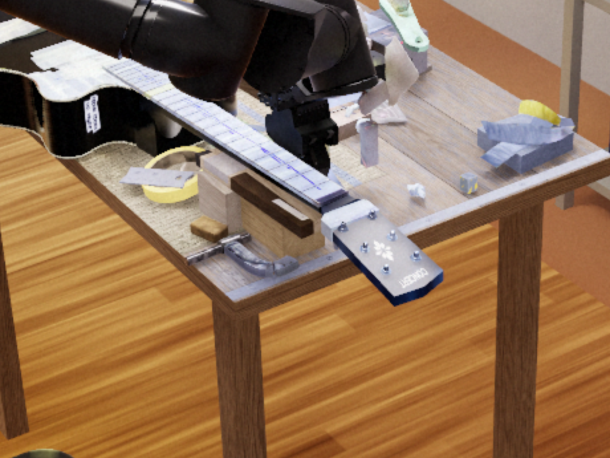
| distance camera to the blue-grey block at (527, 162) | 2.37 m |
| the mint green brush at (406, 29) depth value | 2.56 m |
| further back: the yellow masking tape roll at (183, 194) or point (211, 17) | the yellow masking tape roll at (183, 194) |
